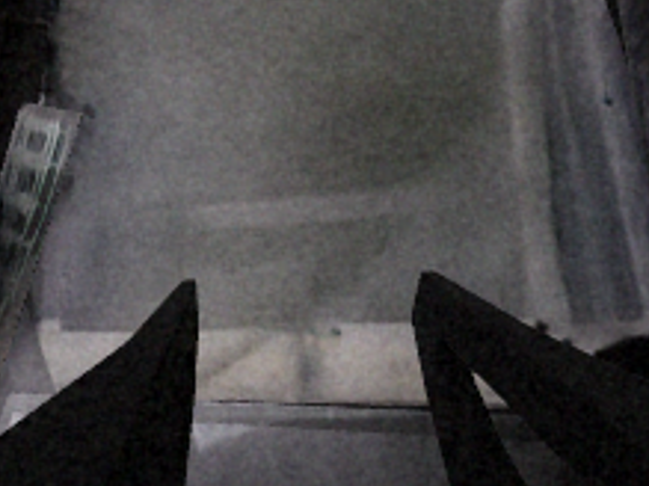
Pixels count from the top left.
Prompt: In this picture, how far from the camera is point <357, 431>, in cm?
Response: 27.1 centimeters

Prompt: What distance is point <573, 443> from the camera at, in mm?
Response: 73 millimeters

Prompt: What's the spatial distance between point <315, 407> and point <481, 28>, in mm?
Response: 209 millimeters

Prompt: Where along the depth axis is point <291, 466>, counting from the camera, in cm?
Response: 27.1 centimeters

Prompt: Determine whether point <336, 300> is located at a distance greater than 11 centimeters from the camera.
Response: yes

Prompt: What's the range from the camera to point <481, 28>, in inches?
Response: 11.3 inches

